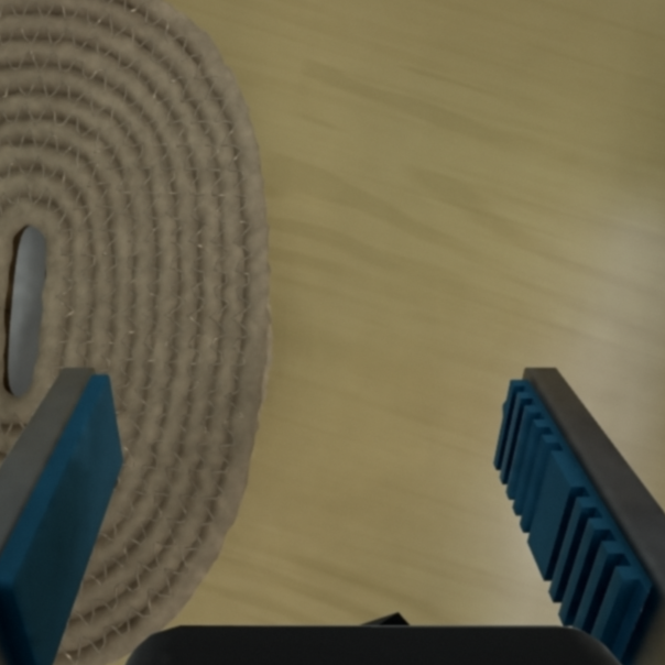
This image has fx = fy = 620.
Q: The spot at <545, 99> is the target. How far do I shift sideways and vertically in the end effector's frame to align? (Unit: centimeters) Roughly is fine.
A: right: 12 centimeters and up: 3 centimeters
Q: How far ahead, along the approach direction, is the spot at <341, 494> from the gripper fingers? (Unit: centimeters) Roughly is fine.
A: roughly 12 centimeters
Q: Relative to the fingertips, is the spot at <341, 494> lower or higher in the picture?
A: lower
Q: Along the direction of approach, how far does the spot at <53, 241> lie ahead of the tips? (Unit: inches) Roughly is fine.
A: roughly 4 inches
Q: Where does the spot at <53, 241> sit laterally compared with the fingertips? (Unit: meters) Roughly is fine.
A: left: 0.08 meters
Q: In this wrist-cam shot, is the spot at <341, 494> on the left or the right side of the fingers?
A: right
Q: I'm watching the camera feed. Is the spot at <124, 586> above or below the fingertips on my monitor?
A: below
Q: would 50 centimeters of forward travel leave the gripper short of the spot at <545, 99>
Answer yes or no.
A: no
